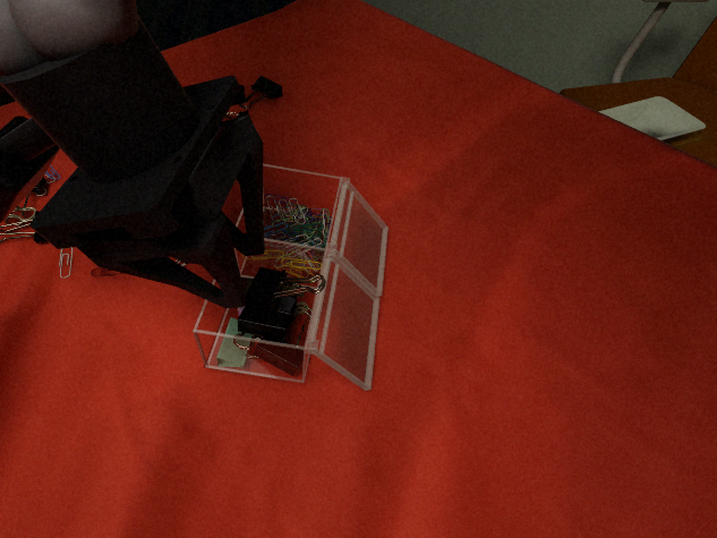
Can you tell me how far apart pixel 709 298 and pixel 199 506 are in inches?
17.60

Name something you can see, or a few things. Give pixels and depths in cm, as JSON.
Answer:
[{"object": "black binder clip", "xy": [269, 323], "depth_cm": 28.0}]

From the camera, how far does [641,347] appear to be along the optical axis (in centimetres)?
34.8

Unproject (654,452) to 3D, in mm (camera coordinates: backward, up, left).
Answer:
(-296, -126, -203)

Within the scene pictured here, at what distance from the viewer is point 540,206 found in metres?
0.44

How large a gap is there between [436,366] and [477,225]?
6.24 inches

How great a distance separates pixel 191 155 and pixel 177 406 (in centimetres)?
17.0

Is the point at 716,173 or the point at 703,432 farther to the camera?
the point at 716,173

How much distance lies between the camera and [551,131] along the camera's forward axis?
530mm

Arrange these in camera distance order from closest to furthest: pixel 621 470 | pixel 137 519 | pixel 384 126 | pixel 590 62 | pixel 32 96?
pixel 32 96
pixel 137 519
pixel 621 470
pixel 384 126
pixel 590 62

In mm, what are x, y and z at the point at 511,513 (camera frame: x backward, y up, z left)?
(-261, -148, -93)

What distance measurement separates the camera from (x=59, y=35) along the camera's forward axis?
14.3 cm

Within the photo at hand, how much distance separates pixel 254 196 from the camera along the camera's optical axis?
0.24m

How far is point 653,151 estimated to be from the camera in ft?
1.75

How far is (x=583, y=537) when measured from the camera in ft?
0.84

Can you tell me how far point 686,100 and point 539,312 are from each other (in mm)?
1368

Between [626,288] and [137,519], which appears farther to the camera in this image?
[626,288]

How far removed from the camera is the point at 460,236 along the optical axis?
1.312 feet
